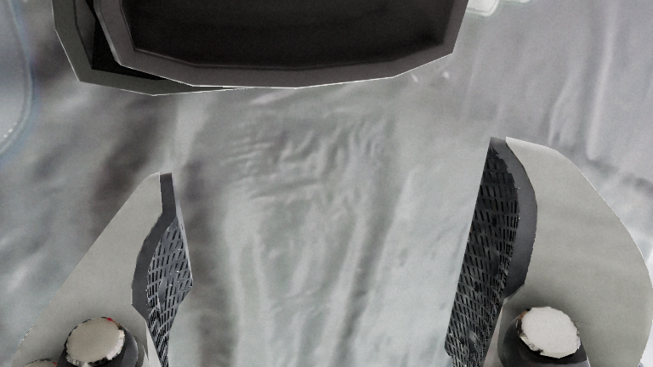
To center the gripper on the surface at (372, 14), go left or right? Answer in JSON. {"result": "right"}
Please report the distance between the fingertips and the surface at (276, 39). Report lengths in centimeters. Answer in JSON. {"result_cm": 17.7}
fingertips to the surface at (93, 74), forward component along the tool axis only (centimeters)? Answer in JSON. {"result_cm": 13.6}
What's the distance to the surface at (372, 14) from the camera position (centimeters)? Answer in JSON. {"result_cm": 30.3}
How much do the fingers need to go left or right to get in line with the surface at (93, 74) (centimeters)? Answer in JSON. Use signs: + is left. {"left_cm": 11.1}
